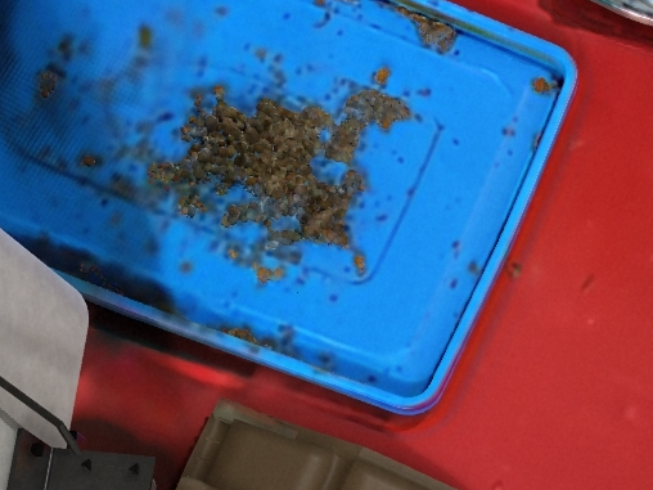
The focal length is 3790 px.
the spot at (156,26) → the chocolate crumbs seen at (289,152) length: 0.07m
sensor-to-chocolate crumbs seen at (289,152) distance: 1.42m
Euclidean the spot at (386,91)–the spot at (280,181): 0.06m
